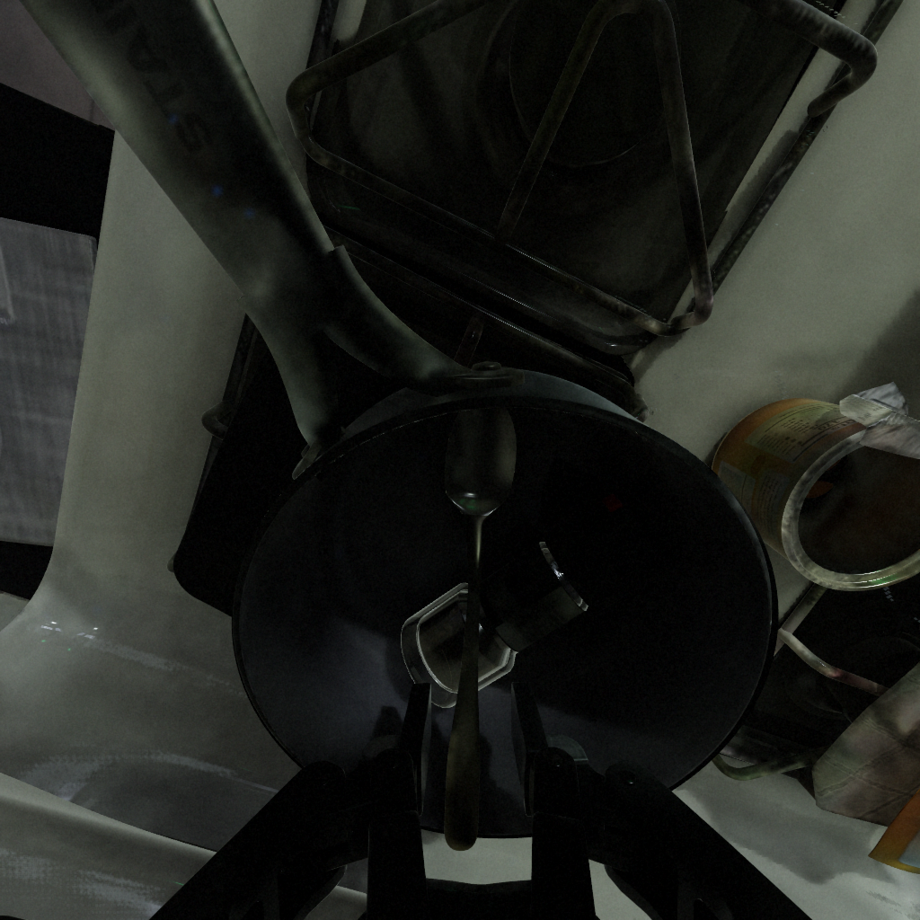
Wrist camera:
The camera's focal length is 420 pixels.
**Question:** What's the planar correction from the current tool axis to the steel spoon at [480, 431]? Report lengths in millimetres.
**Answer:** right 5 / up 110

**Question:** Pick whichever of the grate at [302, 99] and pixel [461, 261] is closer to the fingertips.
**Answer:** pixel [461, 261]

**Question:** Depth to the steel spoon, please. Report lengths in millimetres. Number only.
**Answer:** 186

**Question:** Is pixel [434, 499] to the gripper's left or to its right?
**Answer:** left

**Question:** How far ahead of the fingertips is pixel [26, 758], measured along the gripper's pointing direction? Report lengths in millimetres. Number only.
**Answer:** 44

